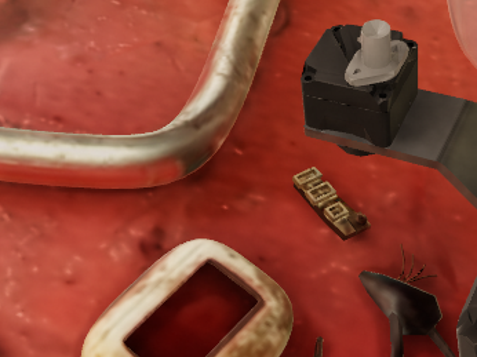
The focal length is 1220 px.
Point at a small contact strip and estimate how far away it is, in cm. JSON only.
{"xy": [342, 226], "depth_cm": 52.3}
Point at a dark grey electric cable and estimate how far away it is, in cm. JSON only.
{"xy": [410, 320], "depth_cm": 49.2}
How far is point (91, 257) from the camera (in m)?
0.513
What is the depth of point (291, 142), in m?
0.557
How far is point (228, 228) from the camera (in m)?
0.526
